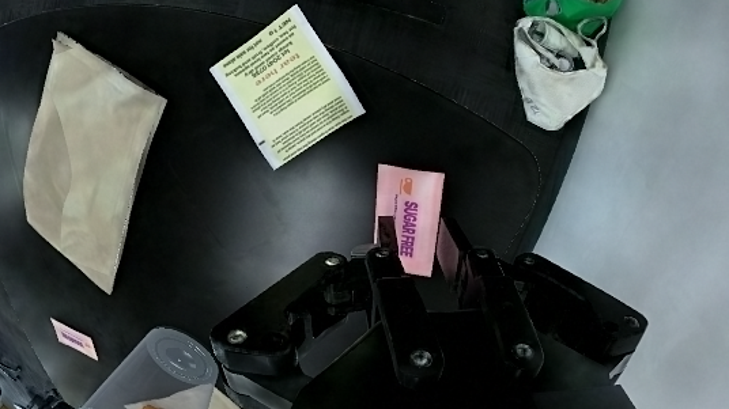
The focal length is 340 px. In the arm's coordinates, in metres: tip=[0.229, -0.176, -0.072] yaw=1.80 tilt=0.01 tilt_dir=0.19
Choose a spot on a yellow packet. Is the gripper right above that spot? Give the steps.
Yellow packet: at (272, 89)
Spot straight below the gripper: (412, 226)
Error right in the picture ≈ -0.074 m
Error up in the picture ≈ 0.071 m
Picture right, in the arm's axes = (cos(yaw), sin(yaw)) = (cos(1.80), sin(1.80)) = (-0.227, 0.974)
Picture up, in the arm's axes = (-sin(yaw), cos(yaw)) = (-0.974, -0.227)
Move = error right × picture right + error up × picture up = -0.074 × (-0.227, 0.974) + 0.071 × (-0.974, -0.227) = (-0.052, -0.088) m
Target = tip + move = (0.229, -0.176) + (-0.052, -0.088) = (0.177, -0.264) m
Length of the move = √((-0.052)² + (-0.088)²) = 0.102 m
Lined up (within 0.02 m)? 0.102 ≥ 0.02, so no
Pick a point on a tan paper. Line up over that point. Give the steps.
Tan paper: at (42, 194)
Spot straight below the gripper: (412, 226)
Error right in the picture ≈ -0.271 m
Error up in the picture ≈ 0.008 m
Picture right, in the arm's axes = (cos(yaw), sin(yaw)) = (cos(1.80), sin(1.80)) = (-0.227, 0.974)
Picture up, in the arm's axes = (-sin(yaw), cos(yaw)) = (-0.974, -0.227)
Move = error right × picture right + error up × picture up = -0.271 × (-0.227, 0.974) + 0.008 × (-0.974, -0.227) = (0.054, -0.266) m
Target = tip + move = (0.229, -0.176) + (0.054, -0.266) = (0.283, -0.442) m
Length of the move = √(0.054² + (-0.266)²) = 0.271 m
Lined up to begin with (within 0.02 m)? 0.271 ≥ 0.02, so no
